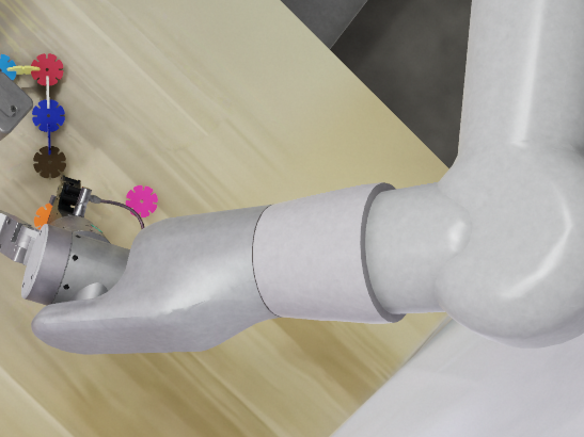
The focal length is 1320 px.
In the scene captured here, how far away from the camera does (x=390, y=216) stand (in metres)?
0.82

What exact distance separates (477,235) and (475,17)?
0.483 ft

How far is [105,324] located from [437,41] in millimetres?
1351

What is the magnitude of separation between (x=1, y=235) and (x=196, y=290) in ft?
0.76

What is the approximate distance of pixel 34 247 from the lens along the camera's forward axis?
978mm

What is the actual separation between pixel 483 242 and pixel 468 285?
2.7 centimetres

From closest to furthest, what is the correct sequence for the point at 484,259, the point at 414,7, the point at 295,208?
the point at 484,259 → the point at 295,208 → the point at 414,7

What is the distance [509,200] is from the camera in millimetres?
791

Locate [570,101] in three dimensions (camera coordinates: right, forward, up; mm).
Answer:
(167, 806, 70)

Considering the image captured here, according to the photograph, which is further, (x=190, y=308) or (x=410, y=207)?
(x=190, y=308)

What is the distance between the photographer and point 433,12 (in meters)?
2.16

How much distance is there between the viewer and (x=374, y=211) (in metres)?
0.83

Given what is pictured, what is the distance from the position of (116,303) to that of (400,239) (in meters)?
0.21

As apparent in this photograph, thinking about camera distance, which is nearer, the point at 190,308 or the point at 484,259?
the point at 484,259

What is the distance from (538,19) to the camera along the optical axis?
2.663 ft

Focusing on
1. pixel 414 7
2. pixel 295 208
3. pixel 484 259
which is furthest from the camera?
pixel 414 7

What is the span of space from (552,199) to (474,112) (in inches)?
3.21

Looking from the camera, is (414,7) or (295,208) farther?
(414,7)

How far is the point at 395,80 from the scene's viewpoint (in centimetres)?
213.7

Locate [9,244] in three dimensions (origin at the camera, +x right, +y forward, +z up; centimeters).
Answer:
(-22.2, 102.4, -2.1)

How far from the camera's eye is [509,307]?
2.555 feet

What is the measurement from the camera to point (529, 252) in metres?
0.78

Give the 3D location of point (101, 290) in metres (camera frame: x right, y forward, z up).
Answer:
(-0.138, 0.951, -0.052)
